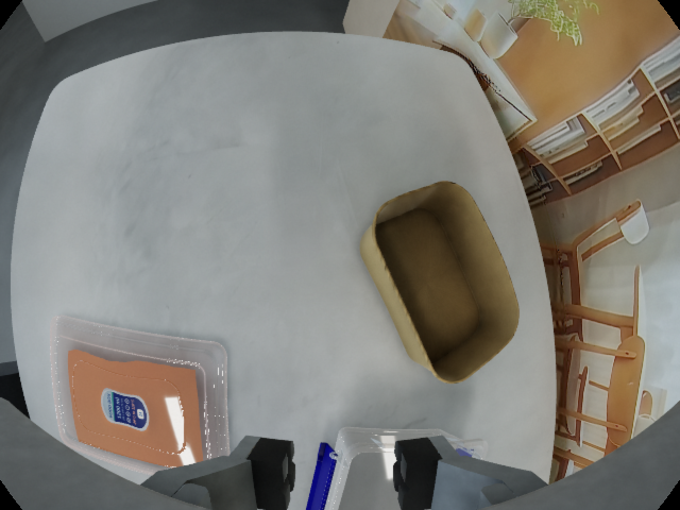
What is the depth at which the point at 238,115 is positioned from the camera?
0.27 metres

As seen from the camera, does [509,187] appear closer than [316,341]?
No

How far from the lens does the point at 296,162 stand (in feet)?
0.89

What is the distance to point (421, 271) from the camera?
27.0 centimetres

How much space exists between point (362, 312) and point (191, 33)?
178.6 cm

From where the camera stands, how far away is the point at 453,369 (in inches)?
8.92

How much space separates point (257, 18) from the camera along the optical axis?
1.20 meters

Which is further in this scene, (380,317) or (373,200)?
(373,200)

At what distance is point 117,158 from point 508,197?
0.48m

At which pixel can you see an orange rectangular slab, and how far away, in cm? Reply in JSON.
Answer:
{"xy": [107, 369], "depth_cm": 17.8}

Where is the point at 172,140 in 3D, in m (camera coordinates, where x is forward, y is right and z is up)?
(0.245, -0.178, 0.121)

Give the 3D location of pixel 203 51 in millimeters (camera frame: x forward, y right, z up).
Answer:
(273, -182, 271)

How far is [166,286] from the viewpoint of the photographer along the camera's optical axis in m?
0.22

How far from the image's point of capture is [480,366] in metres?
0.21

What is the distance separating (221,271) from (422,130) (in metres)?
0.28

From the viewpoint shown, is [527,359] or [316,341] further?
[527,359]

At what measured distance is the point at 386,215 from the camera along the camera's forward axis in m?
0.25

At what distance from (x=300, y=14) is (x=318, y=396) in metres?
1.93
